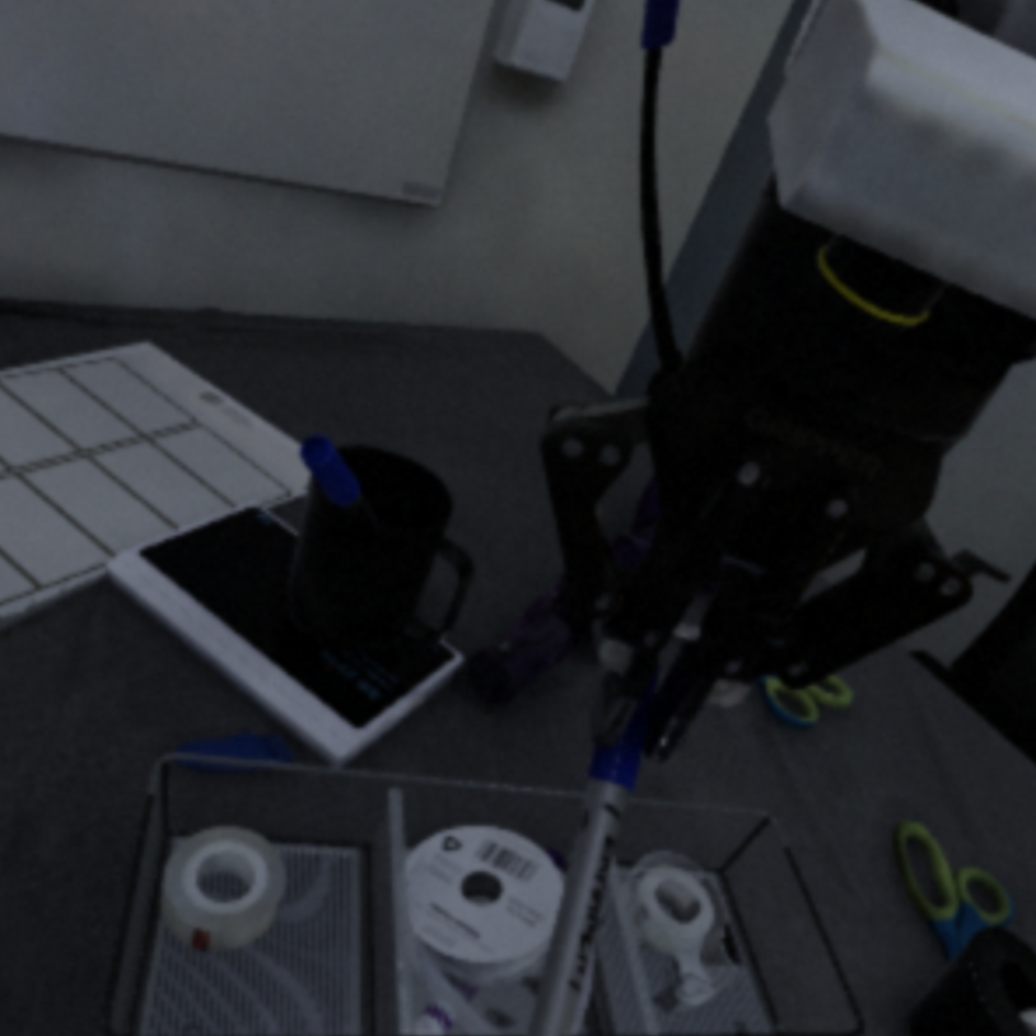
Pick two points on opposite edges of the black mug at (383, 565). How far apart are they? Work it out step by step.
Physical size ~ 12.2 cm
Edges: (366, 653), (405, 455)
Size in pixels = sqrt((405 - 366)**2 + (653 - 455)**2) = 202 px
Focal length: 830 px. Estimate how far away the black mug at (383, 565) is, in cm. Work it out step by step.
Depth = focal length * physical size / size in pixels = 830 * 12.2 / 202 = 50.1 cm
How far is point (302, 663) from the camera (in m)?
0.49
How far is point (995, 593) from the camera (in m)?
1.83
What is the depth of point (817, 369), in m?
0.18
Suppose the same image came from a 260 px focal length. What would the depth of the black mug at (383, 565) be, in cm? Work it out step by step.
Depth = focal length * physical size / size in pixels = 260 * 12.2 / 202 = 15.7 cm
